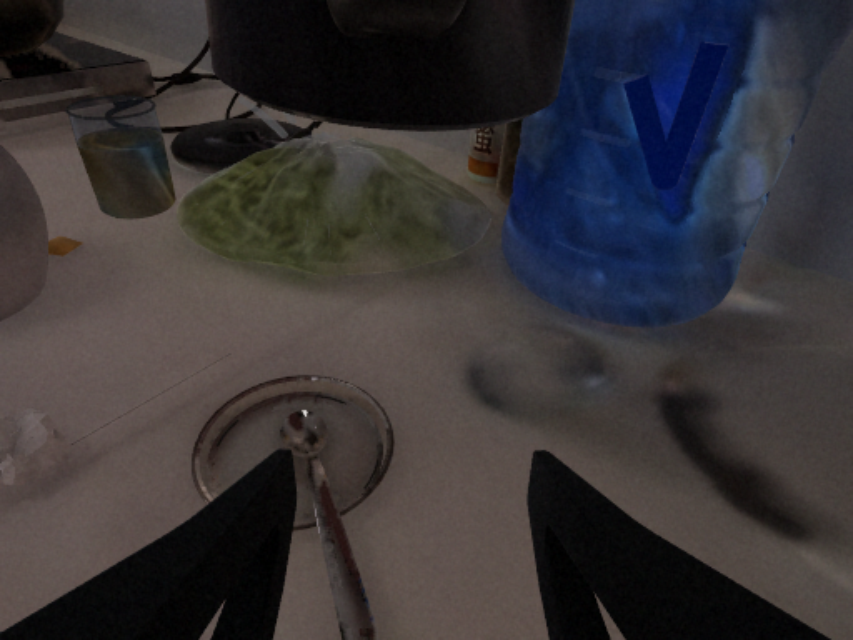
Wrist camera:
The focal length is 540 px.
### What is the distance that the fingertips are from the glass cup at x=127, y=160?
45 centimetres

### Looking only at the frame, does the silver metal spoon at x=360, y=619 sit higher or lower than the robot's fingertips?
lower

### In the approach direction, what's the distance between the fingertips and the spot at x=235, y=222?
33 centimetres

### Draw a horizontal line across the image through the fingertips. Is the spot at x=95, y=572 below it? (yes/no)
yes

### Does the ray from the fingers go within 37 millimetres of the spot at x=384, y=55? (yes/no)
no

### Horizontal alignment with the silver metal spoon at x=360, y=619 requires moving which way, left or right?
left

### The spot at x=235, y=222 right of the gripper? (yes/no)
no

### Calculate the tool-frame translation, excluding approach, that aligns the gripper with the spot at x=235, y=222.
14 centimetres left and 4 centimetres down

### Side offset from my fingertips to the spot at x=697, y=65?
15 centimetres right

